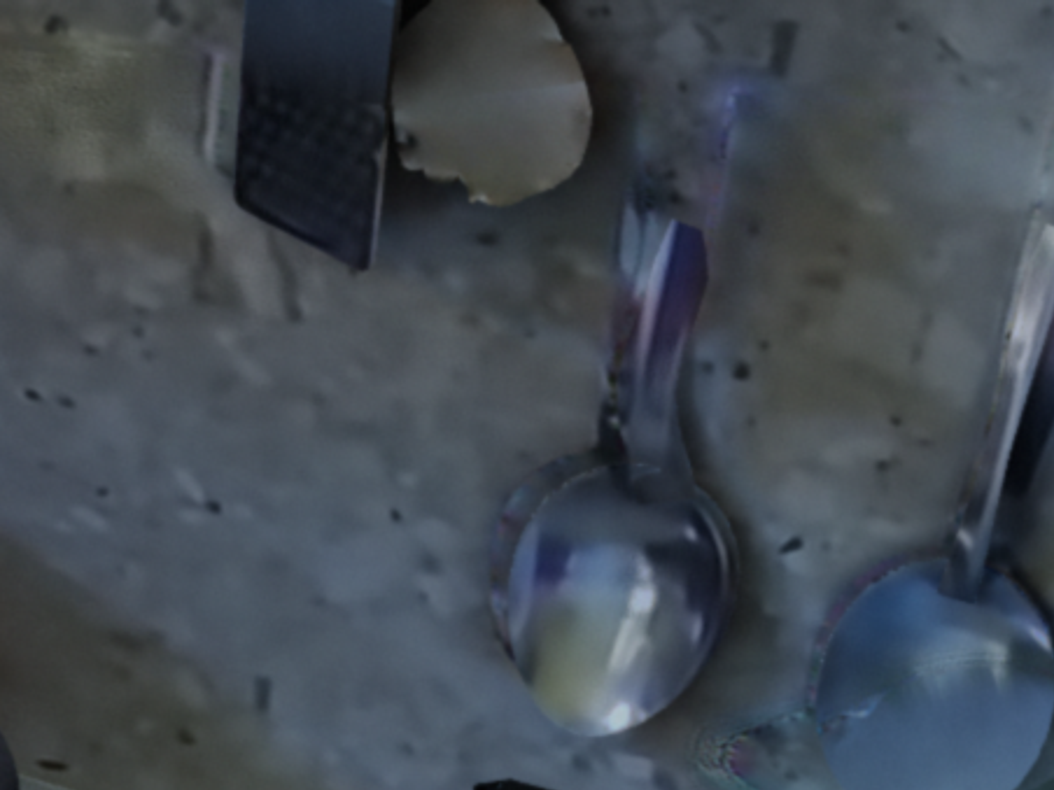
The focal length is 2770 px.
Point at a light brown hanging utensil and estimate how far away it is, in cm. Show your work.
Location: (458, 64)
Edges: (392, 103), (589, 103)
Size in the image = 589 - 392 = 197 px
True size: about 4.8 cm
Depth = focal length * true size / size in the image = 2770 * 4.8 / 197 = 67.5 cm
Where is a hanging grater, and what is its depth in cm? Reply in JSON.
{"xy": [311, 108], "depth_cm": 67.6}
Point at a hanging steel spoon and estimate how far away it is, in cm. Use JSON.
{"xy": [630, 548], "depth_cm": 76.1}
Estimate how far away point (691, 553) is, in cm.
75.8
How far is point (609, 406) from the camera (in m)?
0.735
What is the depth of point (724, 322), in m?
0.709
